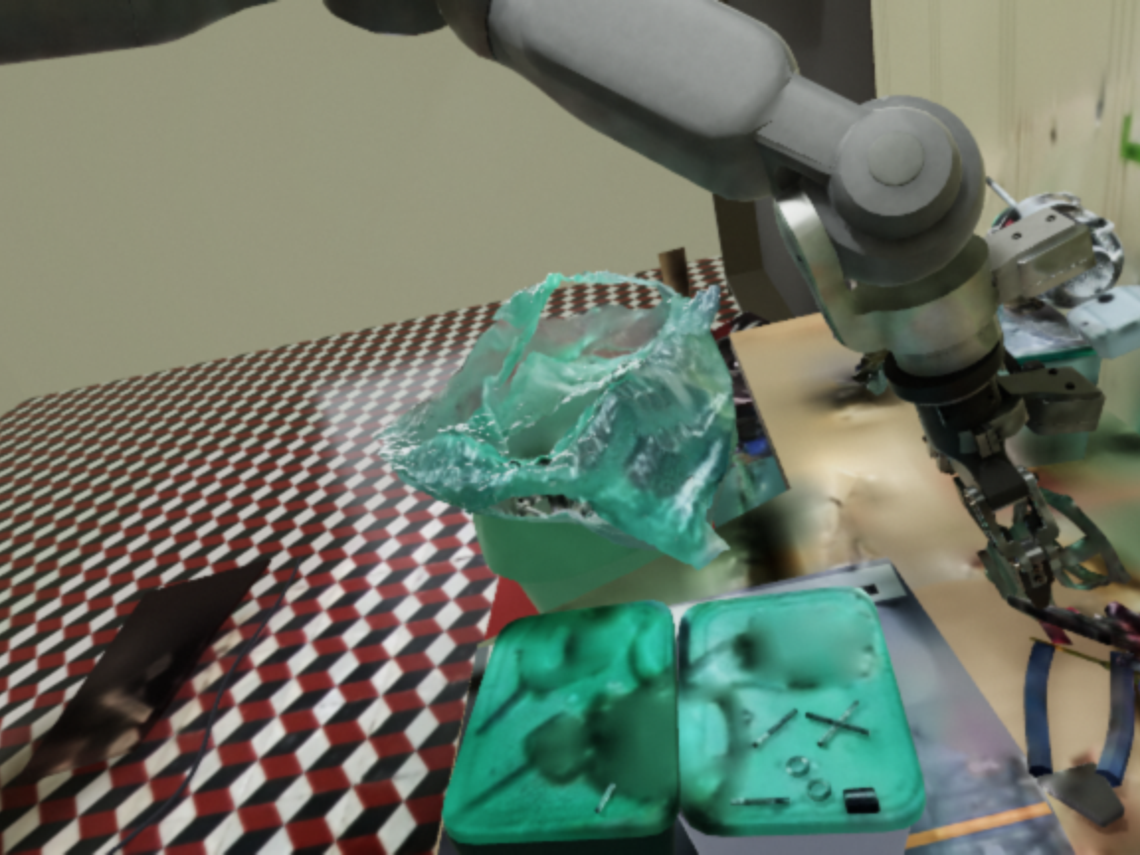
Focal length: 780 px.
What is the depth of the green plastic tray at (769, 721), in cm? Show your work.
True size ≈ 13.4 cm
Endpoints: (679, 723), (906, 719)
Size in pixels = √((906 - 679)² + (723 - 719)²) = 227 px
Distance from the camera = focal length · true size / size in pixels = 780 · 13.4 / 227 = 46.0 cm
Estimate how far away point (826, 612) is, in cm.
53.8
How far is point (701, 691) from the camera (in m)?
0.496
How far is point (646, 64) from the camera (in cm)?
40.2
